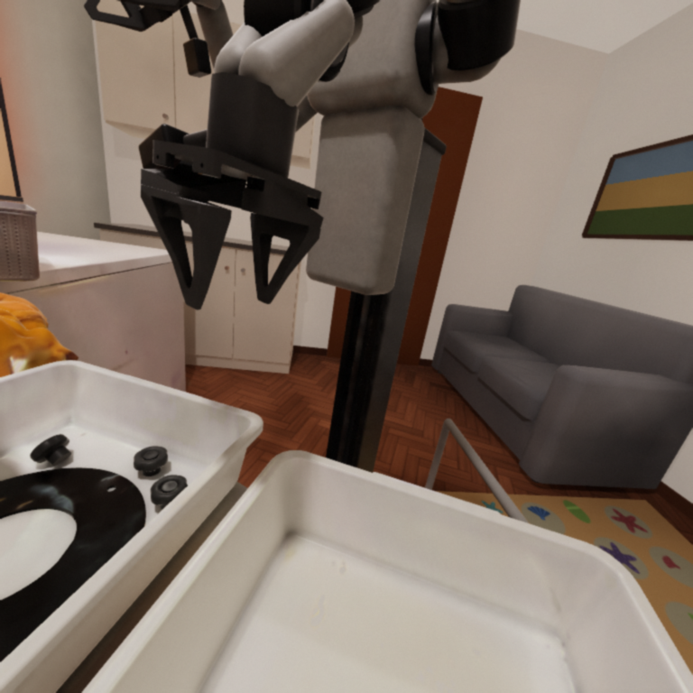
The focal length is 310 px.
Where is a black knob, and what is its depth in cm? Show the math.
Position in the image: (48, 451)
Opposite edges: (44, 440), (59, 463)
Apparent span = √((59 − 44)² + (463 − 440)²) = 27 px
Real span ≈ 3.1 cm
Distance = focal length × real span / apparent span = 310 × 3.1 / 27 = 35.6 cm
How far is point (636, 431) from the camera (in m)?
1.450
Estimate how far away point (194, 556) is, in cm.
20.8
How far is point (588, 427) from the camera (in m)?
1.413
